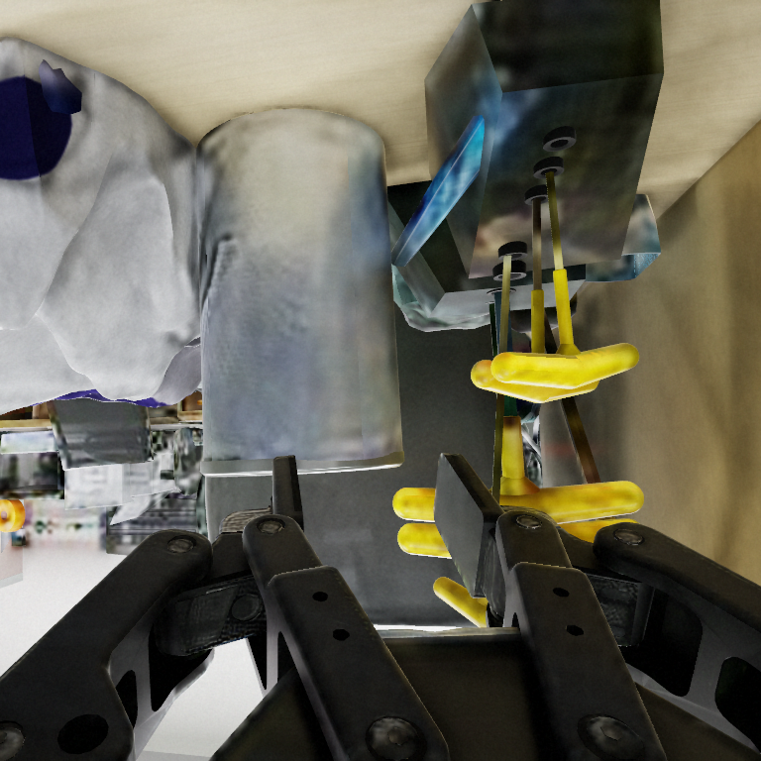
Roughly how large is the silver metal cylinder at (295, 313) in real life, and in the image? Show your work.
Actual size: about 15.3 cm
Opposite edges: (286, 108), (302, 473)
Apparent size = sqrt((302 - 286)^2 + (473 - 108)^2) = 365 px
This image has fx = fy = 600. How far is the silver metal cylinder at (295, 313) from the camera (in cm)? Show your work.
Depth = focal length * actual size / apparent size = 600 * 15.3 / 365 = 25.2 cm
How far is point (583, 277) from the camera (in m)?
0.311
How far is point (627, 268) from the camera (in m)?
0.405
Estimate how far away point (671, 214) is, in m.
0.380
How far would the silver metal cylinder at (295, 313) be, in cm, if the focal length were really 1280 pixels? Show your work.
Depth = focal length * actual size / apparent size = 1280 * 15.3 / 365 = 53.7 cm
